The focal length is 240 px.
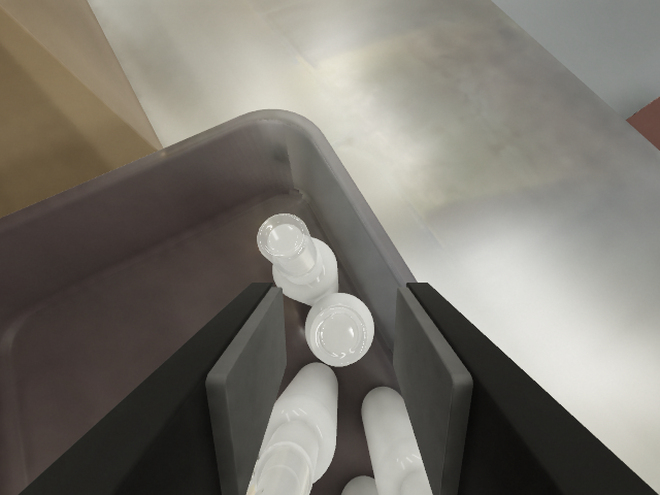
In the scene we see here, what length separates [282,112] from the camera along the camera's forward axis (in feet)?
0.634

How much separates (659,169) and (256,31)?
0.546 meters

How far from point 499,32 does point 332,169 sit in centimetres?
38.3

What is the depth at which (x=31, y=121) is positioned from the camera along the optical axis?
0.198 metres

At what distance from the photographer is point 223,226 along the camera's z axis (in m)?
0.261

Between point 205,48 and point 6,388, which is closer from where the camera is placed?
point 6,388

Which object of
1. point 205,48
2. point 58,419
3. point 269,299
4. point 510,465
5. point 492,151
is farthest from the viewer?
point 205,48

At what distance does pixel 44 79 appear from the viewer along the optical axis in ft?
0.601

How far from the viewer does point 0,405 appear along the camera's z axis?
21.6 cm

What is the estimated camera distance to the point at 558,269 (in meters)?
0.235

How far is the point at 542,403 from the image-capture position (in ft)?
0.094

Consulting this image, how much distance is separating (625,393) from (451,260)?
18.6cm

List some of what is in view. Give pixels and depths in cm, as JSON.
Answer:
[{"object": "white bottle", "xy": [293, 425], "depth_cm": 11.0}]

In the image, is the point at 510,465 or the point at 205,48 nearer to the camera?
the point at 510,465

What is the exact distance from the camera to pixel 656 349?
0.688ft

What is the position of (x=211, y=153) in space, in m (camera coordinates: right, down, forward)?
(-0.095, -0.077, 0.199)

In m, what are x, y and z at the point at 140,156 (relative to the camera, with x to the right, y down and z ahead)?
(-0.202, -0.098, 0.265)

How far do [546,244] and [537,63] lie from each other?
0.265 meters
